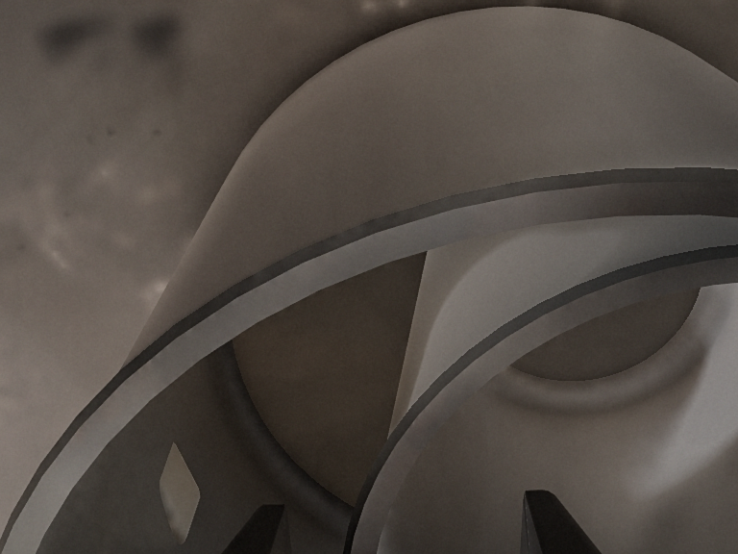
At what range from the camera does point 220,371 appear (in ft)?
0.662

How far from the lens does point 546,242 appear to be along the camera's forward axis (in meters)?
0.114

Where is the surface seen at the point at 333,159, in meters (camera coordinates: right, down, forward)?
(-0.004, -0.013, 0.107)

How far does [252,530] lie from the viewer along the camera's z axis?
0.106 metres

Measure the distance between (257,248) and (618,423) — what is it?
0.397 feet

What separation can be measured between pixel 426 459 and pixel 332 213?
0.074m

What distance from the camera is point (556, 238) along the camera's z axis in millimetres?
114

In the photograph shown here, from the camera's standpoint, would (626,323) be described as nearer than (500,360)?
No

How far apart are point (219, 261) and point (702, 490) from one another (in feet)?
0.352

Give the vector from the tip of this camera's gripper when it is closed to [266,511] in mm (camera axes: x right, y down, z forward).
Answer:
(-16, -4, -5)

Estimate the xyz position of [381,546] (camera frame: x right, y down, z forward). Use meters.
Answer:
(0.001, 0.031, 0.113)

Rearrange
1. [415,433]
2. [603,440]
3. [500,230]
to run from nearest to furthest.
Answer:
[500,230] → [415,433] → [603,440]

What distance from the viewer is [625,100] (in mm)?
103

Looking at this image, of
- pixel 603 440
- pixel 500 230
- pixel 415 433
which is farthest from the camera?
pixel 603 440

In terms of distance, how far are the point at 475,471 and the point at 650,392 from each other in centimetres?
4.8

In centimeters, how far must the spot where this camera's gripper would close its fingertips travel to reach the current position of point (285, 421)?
9.6

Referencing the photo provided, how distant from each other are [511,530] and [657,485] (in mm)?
31

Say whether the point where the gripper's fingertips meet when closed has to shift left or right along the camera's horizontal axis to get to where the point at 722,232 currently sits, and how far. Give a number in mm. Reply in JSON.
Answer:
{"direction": "right", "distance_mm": 32}

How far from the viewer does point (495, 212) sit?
0.237 feet

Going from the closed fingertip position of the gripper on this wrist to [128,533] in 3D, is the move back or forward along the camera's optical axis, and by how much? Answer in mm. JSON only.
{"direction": "forward", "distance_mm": 25}

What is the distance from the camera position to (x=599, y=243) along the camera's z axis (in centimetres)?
10.5

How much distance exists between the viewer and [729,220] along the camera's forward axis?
105 millimetres

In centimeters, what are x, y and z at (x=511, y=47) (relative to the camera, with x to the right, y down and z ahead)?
(2.0, -3.1, 13.4)

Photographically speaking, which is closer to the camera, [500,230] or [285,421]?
[500,230]

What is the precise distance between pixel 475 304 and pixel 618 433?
0.090m

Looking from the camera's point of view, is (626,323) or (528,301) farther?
(626,323)

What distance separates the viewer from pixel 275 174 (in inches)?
4.67
